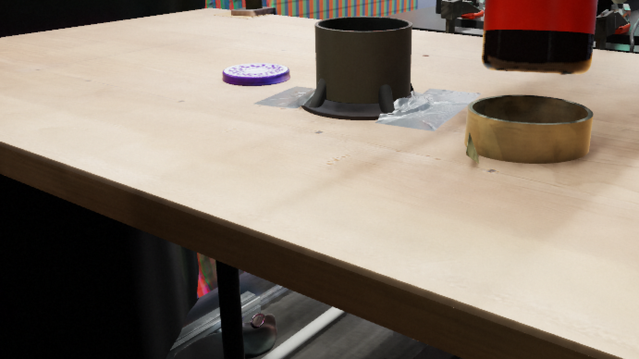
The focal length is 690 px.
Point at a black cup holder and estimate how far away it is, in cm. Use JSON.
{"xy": [360, 65], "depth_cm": 53.6}
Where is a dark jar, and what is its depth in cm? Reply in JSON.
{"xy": [559, 21], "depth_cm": 42.2}
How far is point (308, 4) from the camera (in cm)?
171.3
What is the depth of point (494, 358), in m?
0.28
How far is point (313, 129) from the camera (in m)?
0.52
